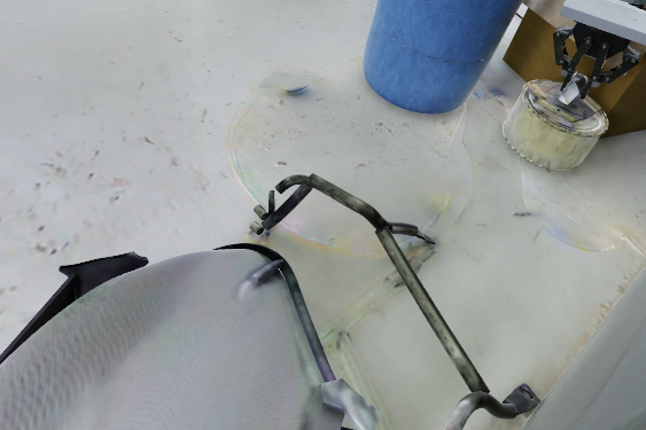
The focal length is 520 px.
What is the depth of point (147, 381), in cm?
33.1
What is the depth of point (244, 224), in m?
0.69
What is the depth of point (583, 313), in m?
0.70
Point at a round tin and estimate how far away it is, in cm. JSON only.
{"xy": [550, 155], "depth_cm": 89.2}
